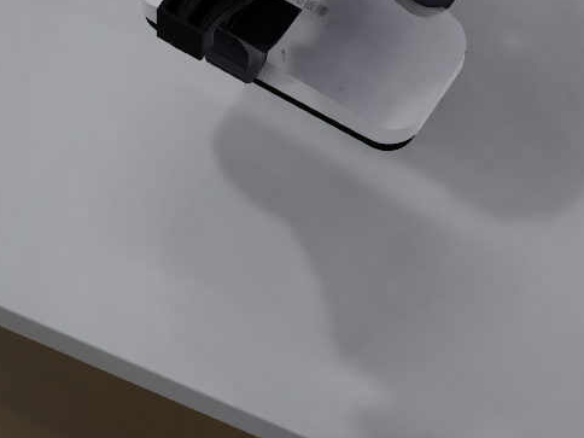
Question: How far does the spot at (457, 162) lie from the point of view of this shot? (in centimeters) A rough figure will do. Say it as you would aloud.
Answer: One hundred thirty-six centimetres.

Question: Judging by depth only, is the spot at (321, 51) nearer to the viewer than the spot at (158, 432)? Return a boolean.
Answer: True

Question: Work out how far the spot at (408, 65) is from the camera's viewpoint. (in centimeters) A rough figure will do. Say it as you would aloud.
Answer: One hundred twenty-nine centimetres.

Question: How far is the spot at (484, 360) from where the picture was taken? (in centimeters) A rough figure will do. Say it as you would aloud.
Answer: One hundred thirty-two centimetres.

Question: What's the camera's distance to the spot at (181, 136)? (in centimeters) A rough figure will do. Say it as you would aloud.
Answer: One hundred thirty-six centimetres.

